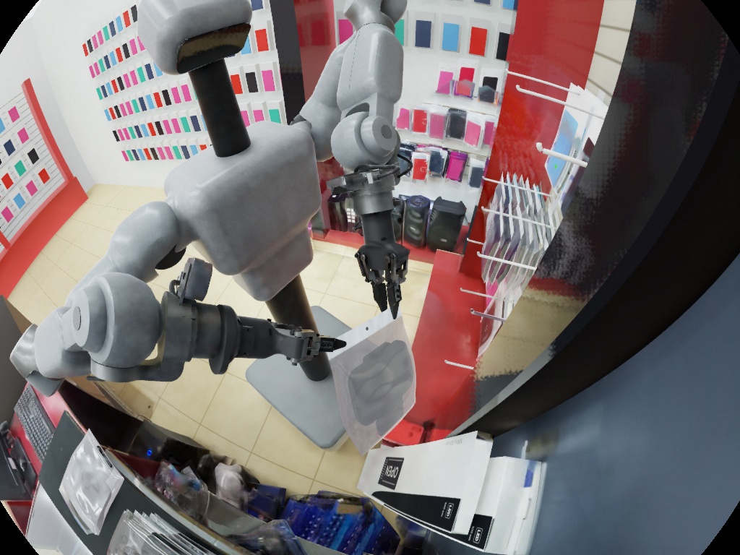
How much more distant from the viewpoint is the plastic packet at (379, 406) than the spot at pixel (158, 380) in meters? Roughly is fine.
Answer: 0.25
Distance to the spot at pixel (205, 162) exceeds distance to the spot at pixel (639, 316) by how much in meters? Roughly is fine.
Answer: 0.21
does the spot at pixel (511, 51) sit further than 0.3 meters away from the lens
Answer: Yes
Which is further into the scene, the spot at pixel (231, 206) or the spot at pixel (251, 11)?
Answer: spot at pixel (231, 206)
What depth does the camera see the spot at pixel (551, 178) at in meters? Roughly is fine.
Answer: 0.79
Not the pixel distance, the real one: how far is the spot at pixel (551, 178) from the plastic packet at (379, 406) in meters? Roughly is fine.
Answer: 0.83
